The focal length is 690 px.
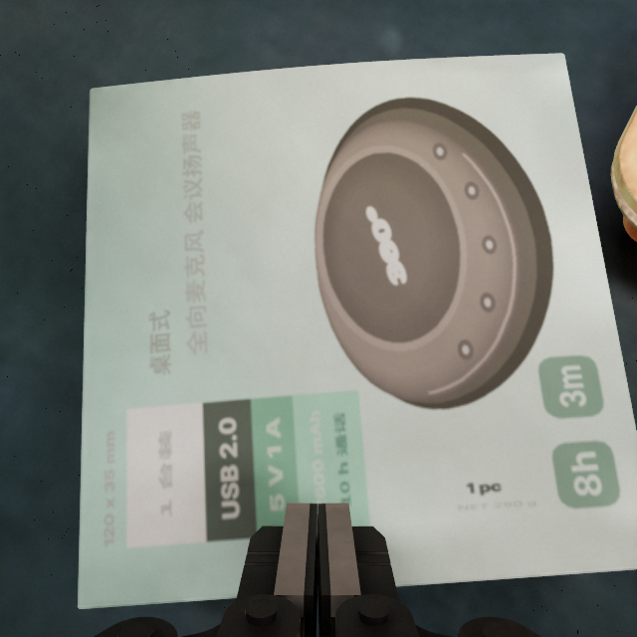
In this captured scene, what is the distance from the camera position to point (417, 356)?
0.202 metres

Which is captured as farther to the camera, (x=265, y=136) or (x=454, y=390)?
(x=265, y=136)

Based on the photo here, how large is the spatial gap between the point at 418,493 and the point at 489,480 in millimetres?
20

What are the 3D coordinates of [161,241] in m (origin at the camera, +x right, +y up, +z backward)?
(-0.049, 0.024, -0.214)

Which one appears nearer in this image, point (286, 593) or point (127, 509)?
point (286, 593)

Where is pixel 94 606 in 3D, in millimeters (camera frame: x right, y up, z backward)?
(-61, -79, -188)

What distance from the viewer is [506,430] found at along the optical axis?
197 millimetres

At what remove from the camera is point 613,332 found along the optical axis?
0.206m

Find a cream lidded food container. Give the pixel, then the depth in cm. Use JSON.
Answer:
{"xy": [627, 215], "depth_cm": 26.2}

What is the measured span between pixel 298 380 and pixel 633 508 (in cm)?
10.0

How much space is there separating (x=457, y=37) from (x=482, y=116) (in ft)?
0.463

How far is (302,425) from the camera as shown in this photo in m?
0.197

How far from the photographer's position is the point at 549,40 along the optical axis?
341 millimetres

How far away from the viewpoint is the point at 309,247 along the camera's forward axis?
21.1cm

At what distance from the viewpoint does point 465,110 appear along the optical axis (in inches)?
8.81

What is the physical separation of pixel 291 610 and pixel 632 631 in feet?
0.721

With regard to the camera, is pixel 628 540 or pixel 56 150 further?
pixel 56 150

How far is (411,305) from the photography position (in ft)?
0.675
